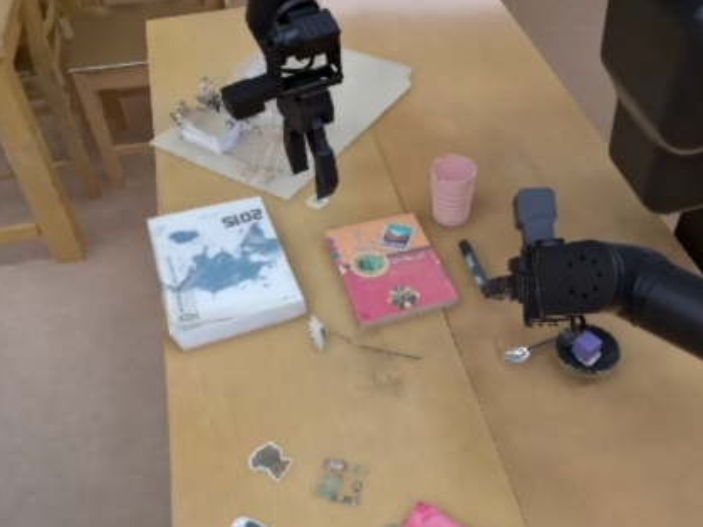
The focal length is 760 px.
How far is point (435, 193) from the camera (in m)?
1.326
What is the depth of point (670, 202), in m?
1.103
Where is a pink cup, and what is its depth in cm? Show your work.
Position in the image: (458, 173)
Endpoints: (453, 154), (453, 226)
Size in pixels = 226 − 154 = 72 px
Physical size ≈ 12.4 cm
Depth = focal length × physical size / size in pixels = 760 × 12.4 / 72 = 130.9 cm
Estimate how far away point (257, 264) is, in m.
1.270
